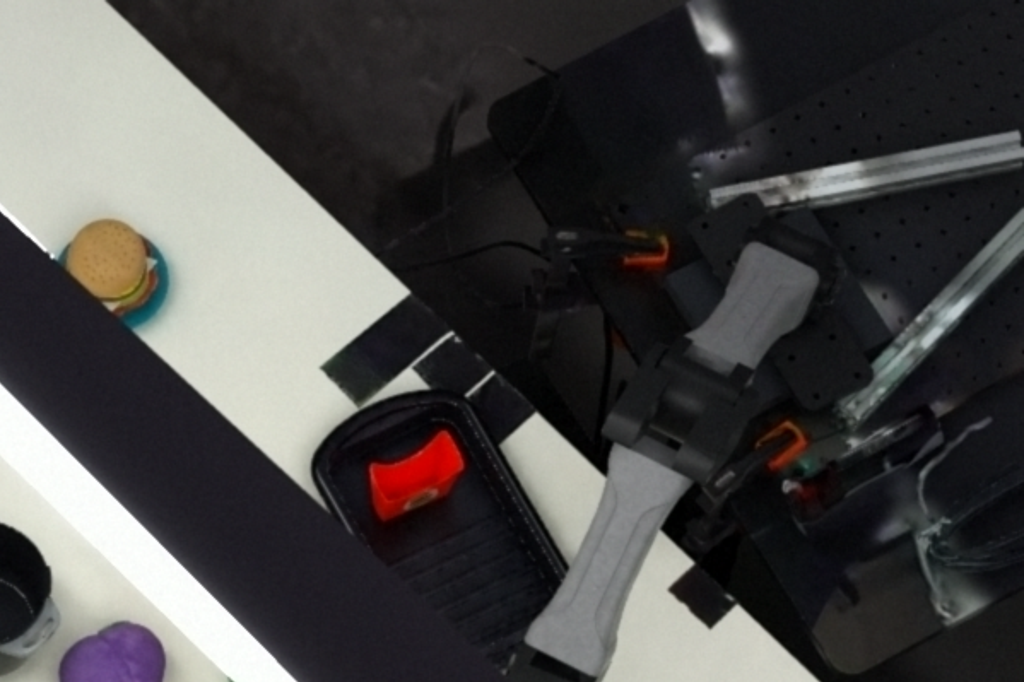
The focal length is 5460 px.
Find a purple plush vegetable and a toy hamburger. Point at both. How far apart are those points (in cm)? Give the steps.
Purple plush vegetable: at (130, 676), depth ≈ 445.0 cm
Toy hamburger: at (110, 264), depth ≈ 456.7 cm
Offset in the image plane ≈ 34.5 cm
Depth offset = 456.7 - 445.0 = 11.7 cm
Distance = √(offset in the image plane² + depth offset²) = √(34.5² + 11.7²) = 36.4 cm
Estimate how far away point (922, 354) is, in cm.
458.6
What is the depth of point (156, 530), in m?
2.730
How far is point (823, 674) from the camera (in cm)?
536.3
